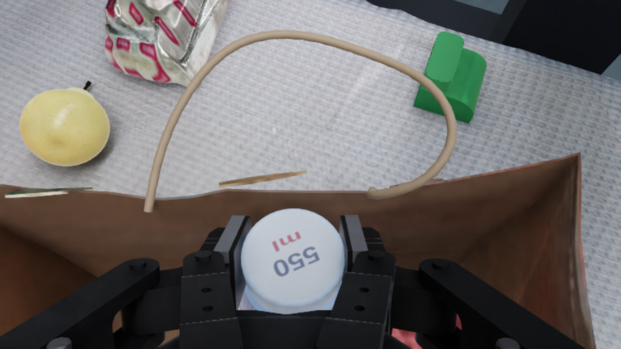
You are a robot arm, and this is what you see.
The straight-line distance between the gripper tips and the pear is 343 millimetres.
